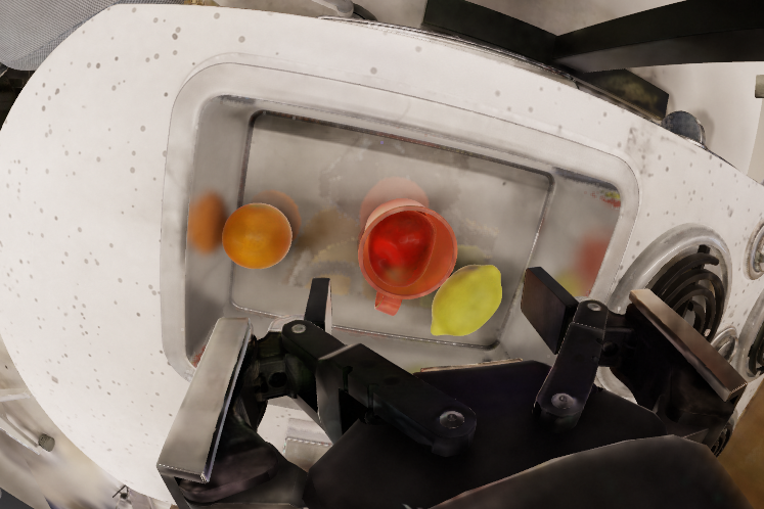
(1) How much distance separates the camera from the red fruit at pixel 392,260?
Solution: In camera coordinates, the red fruit at pixel 392,260 has a depth of 208 millimetres.
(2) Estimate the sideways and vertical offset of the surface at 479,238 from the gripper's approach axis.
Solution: The in-plane displacement from the gripper axis to the surface at 479,238 amounts to 54 millimetres to the right and 14 millimetres down.
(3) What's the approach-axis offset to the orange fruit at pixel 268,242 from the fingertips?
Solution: Moving straight along its axis, the tool tip reaches the level of the orange fruit at pixel 268,242 after 52 millimetres.
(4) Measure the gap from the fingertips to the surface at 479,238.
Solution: The distance from the fingertips to the surface at 479,238 is 102 millimetres.
